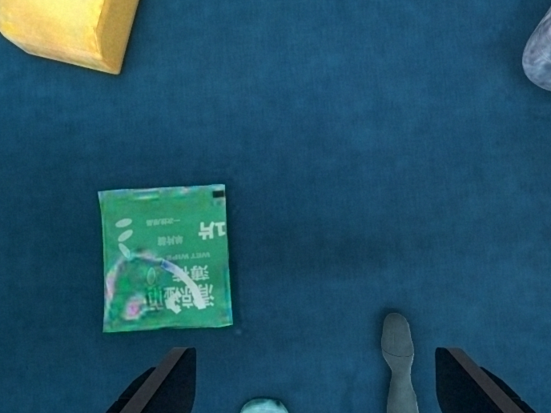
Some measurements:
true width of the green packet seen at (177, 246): 9 cm
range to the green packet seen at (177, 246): 15 cm
